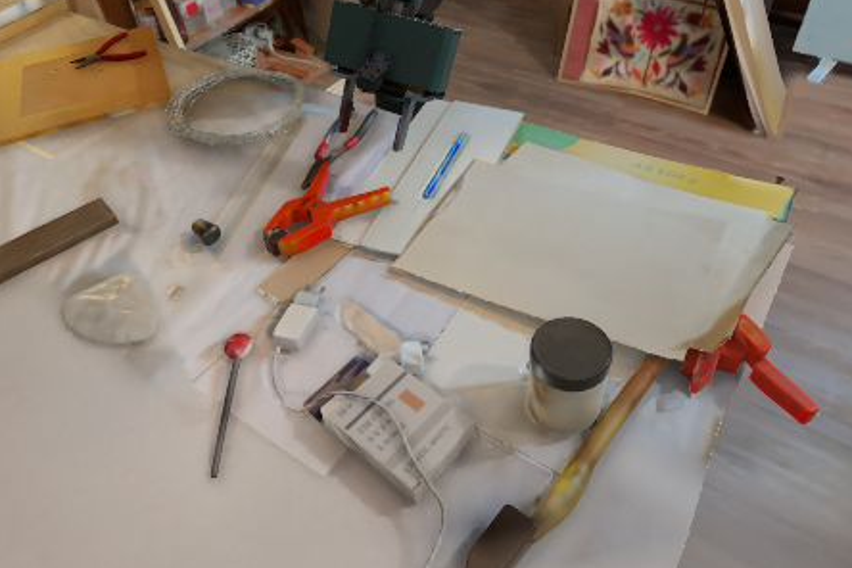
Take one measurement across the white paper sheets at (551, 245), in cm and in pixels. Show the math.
Actual span ≈ 29.8 cm
Endpoints: (441, 211), (707, 293)
Apparent span = √((707 - 441)² + (293 - 211)²) = 278 px
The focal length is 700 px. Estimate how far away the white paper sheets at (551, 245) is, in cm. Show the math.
Depth = focal length · actual span / apparent span = 700 · 29.8 / 278 = 75.0 cm
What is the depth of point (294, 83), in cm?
108.0
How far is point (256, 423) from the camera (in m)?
0.645
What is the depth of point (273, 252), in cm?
80.1
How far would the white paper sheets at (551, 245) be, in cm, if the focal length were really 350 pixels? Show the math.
Depth = focal length · actual span / apparent span = 350 · 29.8 / 278 = 37.5 cm
